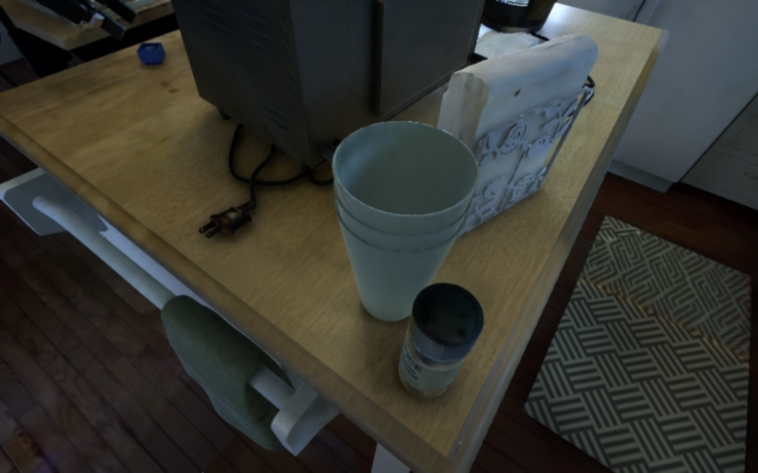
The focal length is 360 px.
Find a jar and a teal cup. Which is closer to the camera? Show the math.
Jar: at (425, 375), depth ≈ 24.9 cm
Teal cup: at (403, 187), depth ≈ 28.7 cm
Depths: 24.9 < 28.7
Closer: jar
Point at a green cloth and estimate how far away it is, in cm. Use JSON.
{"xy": [235, 358], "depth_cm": 38.2}
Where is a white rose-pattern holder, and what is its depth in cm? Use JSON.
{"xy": [496, 187], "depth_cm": 37.3}
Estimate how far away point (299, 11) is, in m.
0.305
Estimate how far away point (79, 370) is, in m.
1.171
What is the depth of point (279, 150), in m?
0.480
